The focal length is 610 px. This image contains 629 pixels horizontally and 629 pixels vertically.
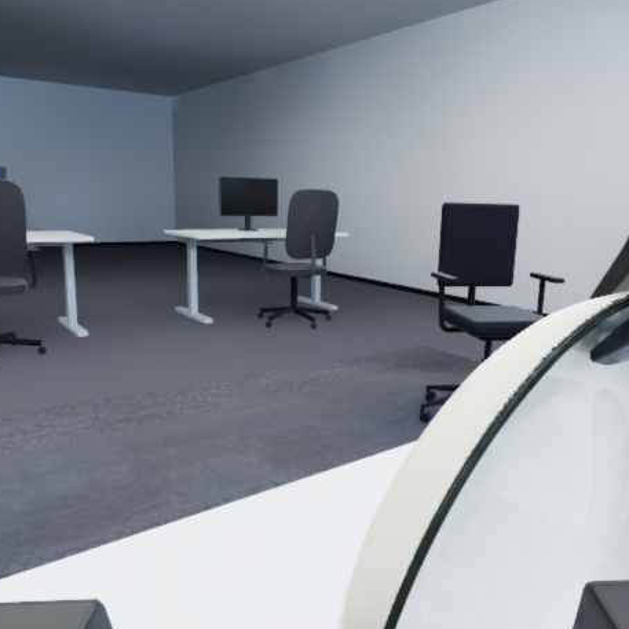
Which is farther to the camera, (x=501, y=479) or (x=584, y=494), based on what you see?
(x=584, y=494)

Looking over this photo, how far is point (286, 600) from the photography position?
0.483m

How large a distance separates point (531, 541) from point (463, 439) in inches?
3.74

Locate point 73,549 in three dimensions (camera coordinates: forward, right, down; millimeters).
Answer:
(1845, -727, 713)

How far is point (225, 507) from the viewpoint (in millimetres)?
627

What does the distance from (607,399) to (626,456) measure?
0.117 feet

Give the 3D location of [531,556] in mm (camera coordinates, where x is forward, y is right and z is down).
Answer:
(195, 71, 79)

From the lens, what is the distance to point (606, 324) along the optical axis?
0.579ft

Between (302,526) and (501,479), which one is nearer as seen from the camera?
(501,479)

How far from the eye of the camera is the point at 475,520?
0.549 feet

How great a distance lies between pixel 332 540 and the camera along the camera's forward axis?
0.569m

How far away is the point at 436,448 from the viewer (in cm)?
12.6

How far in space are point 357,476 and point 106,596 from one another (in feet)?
1.004

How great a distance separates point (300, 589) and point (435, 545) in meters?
0.380

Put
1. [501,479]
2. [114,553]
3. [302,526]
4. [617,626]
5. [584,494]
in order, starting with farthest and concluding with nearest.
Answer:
[302,526]
[114,553]
[584,494]
[501,479]
[617,626]

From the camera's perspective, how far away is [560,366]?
0.580 ft

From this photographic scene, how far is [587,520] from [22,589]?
460mm

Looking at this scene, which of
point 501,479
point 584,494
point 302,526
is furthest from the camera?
point 302,526

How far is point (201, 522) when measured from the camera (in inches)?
23.54

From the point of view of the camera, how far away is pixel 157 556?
1.772 feet

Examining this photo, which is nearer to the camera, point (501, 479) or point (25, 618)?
point (25, 618)

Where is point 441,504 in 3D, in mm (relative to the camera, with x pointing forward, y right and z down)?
(114, 24, 36)

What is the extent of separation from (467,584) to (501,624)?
0.033m
